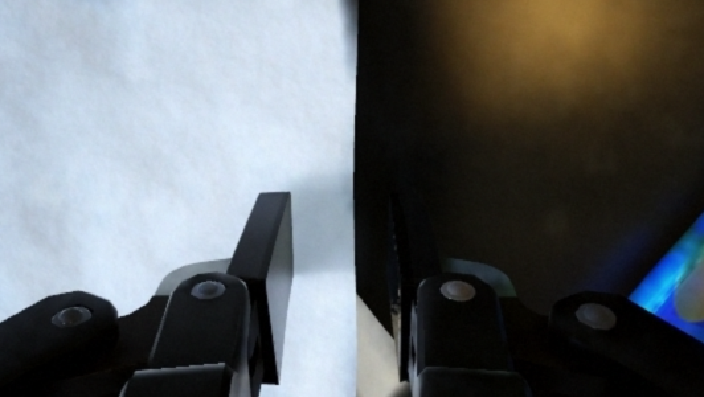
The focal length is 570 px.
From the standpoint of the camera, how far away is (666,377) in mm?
69

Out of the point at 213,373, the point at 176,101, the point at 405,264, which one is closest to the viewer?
the point at 213,373

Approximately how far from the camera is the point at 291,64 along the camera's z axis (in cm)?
12.5

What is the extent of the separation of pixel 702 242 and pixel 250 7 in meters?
0.119

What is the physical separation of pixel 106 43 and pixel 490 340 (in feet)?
0.337

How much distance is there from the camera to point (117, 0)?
0.402ft

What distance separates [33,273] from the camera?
0.141 metres

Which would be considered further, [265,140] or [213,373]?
[265,140]

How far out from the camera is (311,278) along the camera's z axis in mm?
135

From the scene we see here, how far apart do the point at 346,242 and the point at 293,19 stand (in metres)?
0.051

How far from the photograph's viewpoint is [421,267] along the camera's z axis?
0.316 feet

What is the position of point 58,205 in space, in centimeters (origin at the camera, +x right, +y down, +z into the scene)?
(-7.0, 0.2, 13.6)

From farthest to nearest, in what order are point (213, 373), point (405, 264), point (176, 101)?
point (176, 101) → point (405, 264) → point (213, 373)

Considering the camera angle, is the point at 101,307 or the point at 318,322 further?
the point at 318,322

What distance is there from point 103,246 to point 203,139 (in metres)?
0.037

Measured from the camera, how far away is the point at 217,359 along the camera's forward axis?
7.0 cm

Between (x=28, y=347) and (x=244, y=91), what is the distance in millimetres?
70

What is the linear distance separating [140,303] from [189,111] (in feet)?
0.164

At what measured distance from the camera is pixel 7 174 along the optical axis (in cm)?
13.2

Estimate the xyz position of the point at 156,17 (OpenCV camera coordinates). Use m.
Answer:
(-0.042, -0.039, 0.124)

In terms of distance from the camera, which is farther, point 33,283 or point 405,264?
point 33,283

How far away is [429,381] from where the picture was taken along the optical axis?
0.062 meters

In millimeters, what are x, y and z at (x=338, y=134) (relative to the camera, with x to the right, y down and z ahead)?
(-3, -14, 127)
